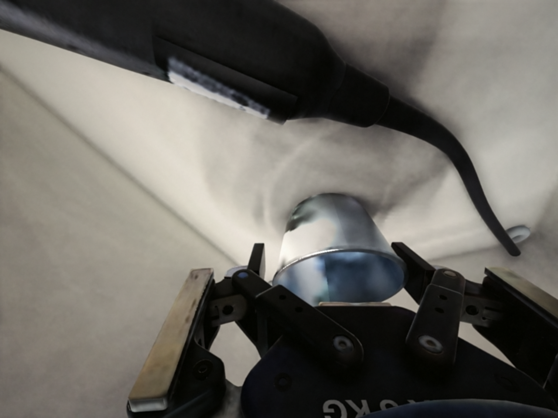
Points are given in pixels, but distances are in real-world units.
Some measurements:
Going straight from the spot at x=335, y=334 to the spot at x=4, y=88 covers 7.4 inches.
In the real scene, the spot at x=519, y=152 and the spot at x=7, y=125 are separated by 11.1 inches, point to point.
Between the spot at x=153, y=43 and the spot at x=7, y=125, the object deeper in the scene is the spot at x=7, y=125.
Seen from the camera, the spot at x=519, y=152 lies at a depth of 5.4 inches.
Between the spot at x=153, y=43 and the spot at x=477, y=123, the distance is 6.1 inches.
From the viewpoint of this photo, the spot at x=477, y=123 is 4.7 inches away.
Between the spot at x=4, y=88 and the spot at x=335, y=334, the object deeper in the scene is the spot at x=4, y=88.
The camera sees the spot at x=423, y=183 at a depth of 5.8 inches.
